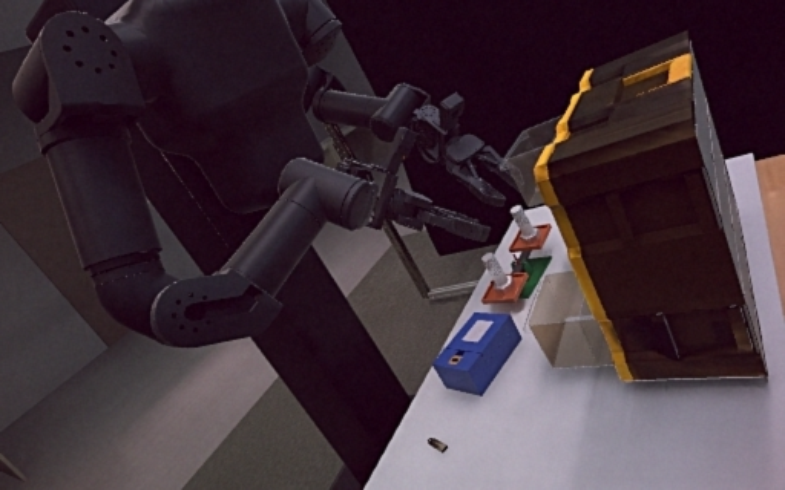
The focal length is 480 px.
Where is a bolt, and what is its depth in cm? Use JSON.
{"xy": [502, 280], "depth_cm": 87.8}
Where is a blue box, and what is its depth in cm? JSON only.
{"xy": [494, 340], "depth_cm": 75.4}
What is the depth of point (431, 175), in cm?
255.7
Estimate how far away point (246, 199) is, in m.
0.74
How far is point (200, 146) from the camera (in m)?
0.70
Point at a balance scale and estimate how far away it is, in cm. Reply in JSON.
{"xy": [529, 267], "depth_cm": 94.3}
